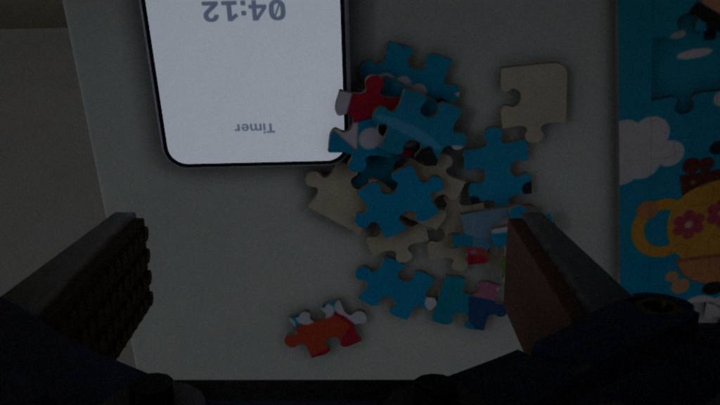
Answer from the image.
**Question:** Say the depth of the point at [377, 17]. Use inches. Return JSON.
**Answer:** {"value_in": 12.7}

**Question:** Looking at this photo, would you say the point at [607, 339] is nearer to the camera than the point at [622, 78]? Return JSON.
**Answer:** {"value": true}

**Question:** Estimate depth: the point at [299, 367]. Use inches. Return JSON.
**Answer:** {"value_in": 16.1}

